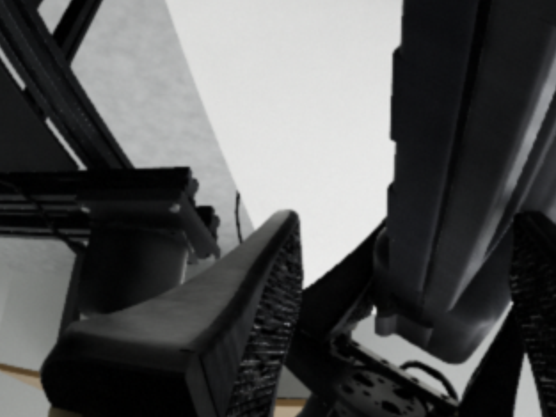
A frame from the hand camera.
Measured from the camera, the point at (84, 174) sits behind the point at (272, 251) by 0.41 m.
Measured from the camera, the point at (142, 265) sits behind the point at (221, 371) by 0.40 m.
Measured from the camera, the point at (178, 118) sits behind the point at (343, 34) by 1.30 m.
